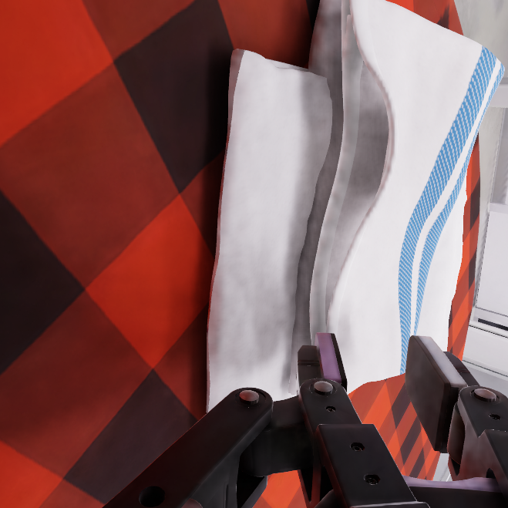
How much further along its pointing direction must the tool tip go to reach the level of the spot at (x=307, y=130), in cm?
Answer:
1.1 centimetres
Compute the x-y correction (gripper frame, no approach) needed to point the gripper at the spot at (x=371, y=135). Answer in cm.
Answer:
left 0.2 centimetres and up 7.7 centimetres
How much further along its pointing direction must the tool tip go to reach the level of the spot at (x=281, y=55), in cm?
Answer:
1.9 centimetres
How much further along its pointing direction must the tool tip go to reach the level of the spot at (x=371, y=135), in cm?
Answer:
1.6 centimetres
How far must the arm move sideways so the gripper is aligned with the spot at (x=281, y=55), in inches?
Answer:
left 1.3 inches
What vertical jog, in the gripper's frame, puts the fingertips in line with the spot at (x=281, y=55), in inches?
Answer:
up 4.1 inches
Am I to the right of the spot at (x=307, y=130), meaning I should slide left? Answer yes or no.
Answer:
yes
